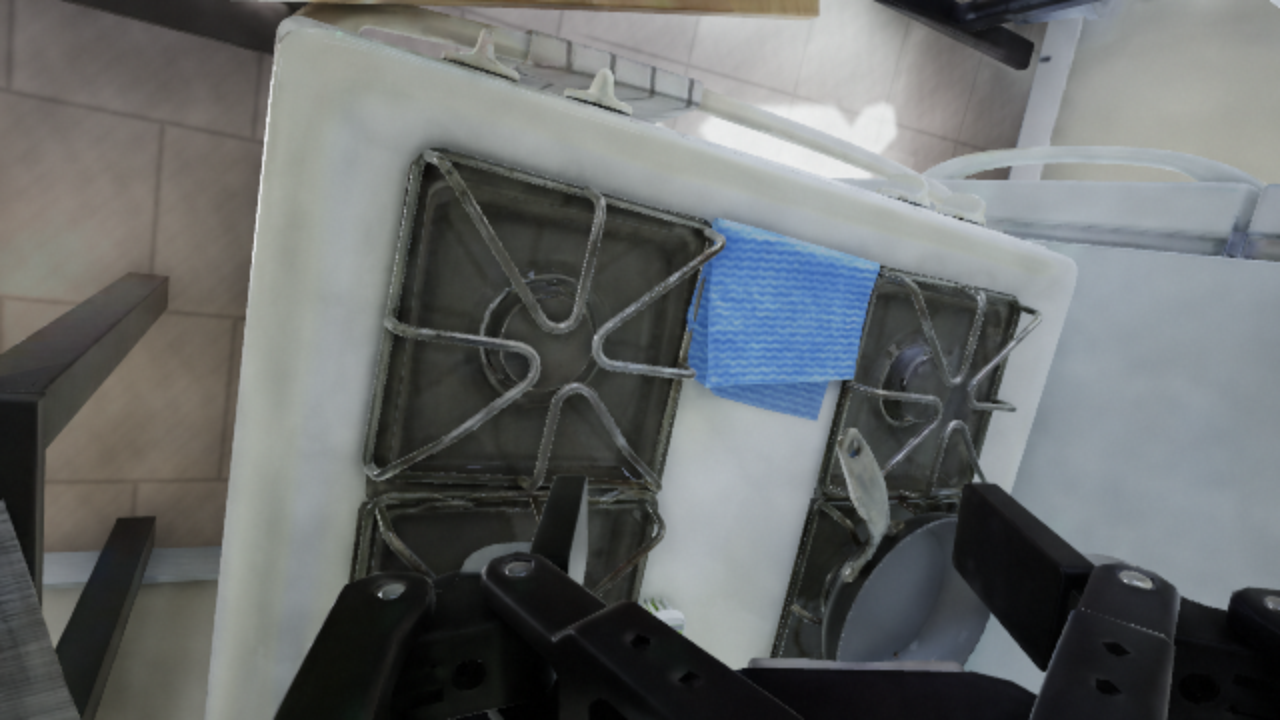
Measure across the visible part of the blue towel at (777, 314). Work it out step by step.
True size ≈ 14.0 cm
Endpoints: (753, 405), (798, 240)
Apparent size = sqrt((798 - 753)^2 + (405 - 240)^2) = 171 px
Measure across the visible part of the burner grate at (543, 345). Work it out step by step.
True size ≈ 21.0 cm
Endpoints: (518, 485), (572, 184)
Apparent size = sqrt((572 - 518)^2 + (485 - 184)^2) = 306 px
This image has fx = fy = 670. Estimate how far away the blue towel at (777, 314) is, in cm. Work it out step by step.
Depth = focal length * true size / apparent size = 670 * 14.0 / 171 = 54.9 cm
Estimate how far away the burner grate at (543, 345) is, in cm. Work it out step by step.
Depth = focal length * true size / apparent size = 670 * 21.0 / 306 = 46.0 cm
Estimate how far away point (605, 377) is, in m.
0.51
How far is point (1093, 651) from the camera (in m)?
0.09
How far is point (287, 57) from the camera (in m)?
0.35
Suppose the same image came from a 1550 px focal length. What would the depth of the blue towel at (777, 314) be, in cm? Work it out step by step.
Depth = focal length * true size / apparent size = 1550 * 14.0 / 171 = 126.9 cm
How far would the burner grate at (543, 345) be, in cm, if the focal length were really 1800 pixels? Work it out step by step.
Depth = focal length * true size / apparent size = 1800 * 21.0 / 306 = 123.5 cm
